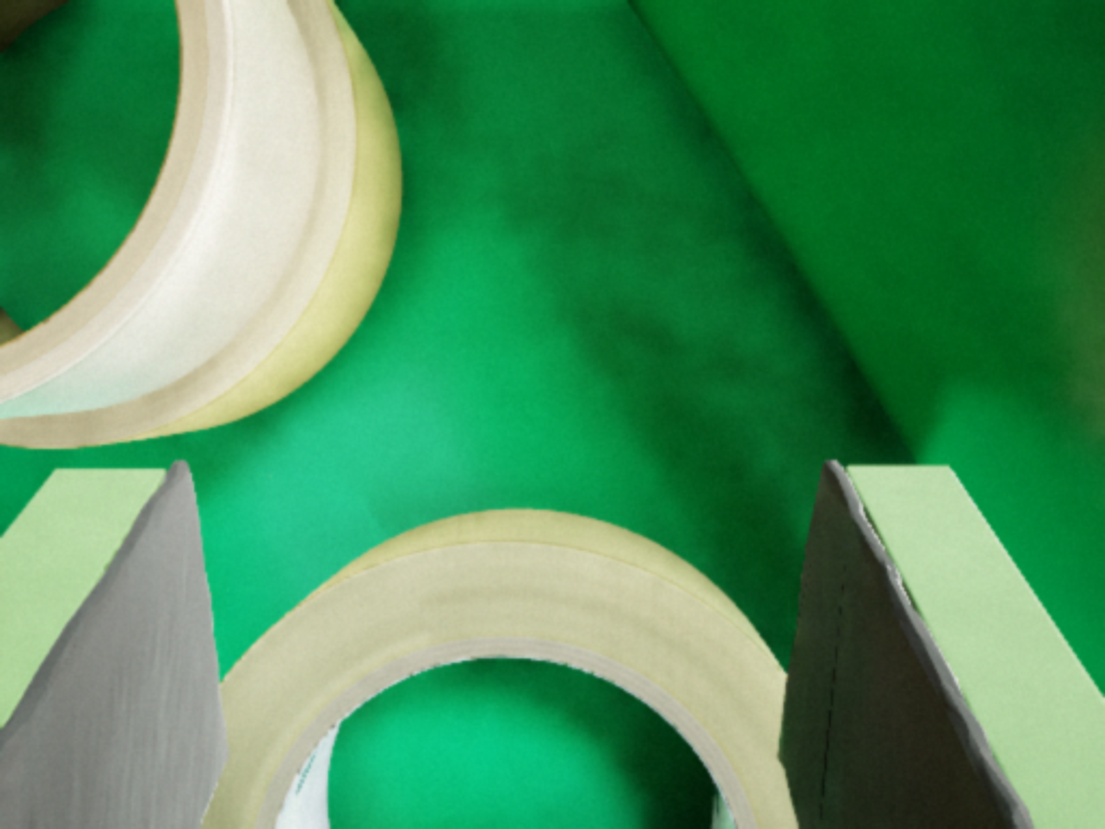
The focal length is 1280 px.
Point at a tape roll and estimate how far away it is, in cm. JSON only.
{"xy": [139, 309], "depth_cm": 15.1}
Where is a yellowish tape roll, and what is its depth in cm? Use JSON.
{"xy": [206, 396], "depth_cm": 20.0}
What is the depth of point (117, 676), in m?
0.07
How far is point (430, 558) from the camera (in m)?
0.20
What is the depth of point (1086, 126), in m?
0.12
